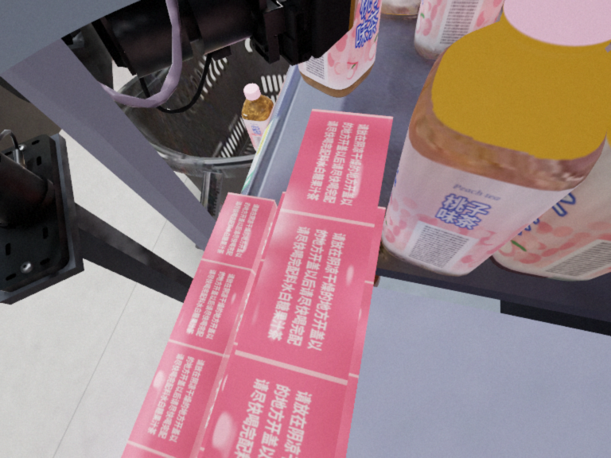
1. Point (531, 255) vs point (45, 165), which is nearer the lens?
point (531, 255)
2. At what distance from the camera does point (305, 379) appear? Give it in centimeters.
around 9.5 cm
3. How long would a straight line from point (269, 355) to point (319, 448) be? Give it in centimeters.
around 2.9 cm
4. Does the gap between the lens and point (444, 64) exceed 30 cm? Write 1 for yes and 0 for no.
0
5. I'm trying to figure out if point (269, 355) or point (483, 218) is closer to the camera. Which?
point (269, 355)
6. Estimate the camera's range to point (319, 448). Give it in centimeters.
around 8.7 cm
7. Using depth, how far is point (444, 64) from point (531, 255)? Give it in centimeters.
around 15.8 cm
8. What is the direct line distance between point (305, 379) and point (483, 218)? Give it in centimeters.
around 13.5 cm
